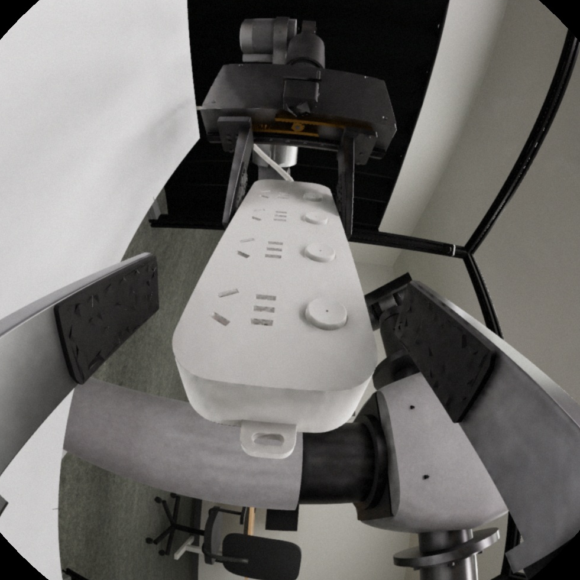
[request] The point at (x=431, y=362) and the white power strip near (x=285, y=311): which of them is farther from the lens?
[A] the white power strip near (x=285, y=311) [B] the point at (x=431, y=362)
[reply] A
[request] When you look at this picture and think about how far things are from the camera, which would you say is nearer, the point at (x=433, y=488) or the point at (x=311, y=502)?
[A] the point at (x=433, y=488) [B] the point at (x=311, y=502)
[reply] A
[request] Need the closer of the point at (x=102, y=423) and the point at (x=423, y=366) to the camera.
[A] the point at (x=423, y=366) [B] the point at (x=102, y=423)
[reply] A
[request] Range to the point at (x=215, y=185)?
[A] 1442 millimeters [B] 2119 millimeters
[reply] A
[request] How far is the point at (x=60, y=453) from me, looking through this camera?
[A] 502 millimeters [B] 74 millimeters [C] 265 millimeters [D] 140 millimeters
[reply] D
[request] How far are the white power strip near (x=285, y=311) and the point at (x=423, y=366) from each other?
[A] 18 millimeters [B] 30 millimeters [C] 11 millimeters [D] 50 millimeters
[reply] D
[request] Estimate the real-world distance between the point at (x=60, y=453) and the point at (x=102, y=423).
[A] 91 millimeters [B] 157 millimeters
[reply] B
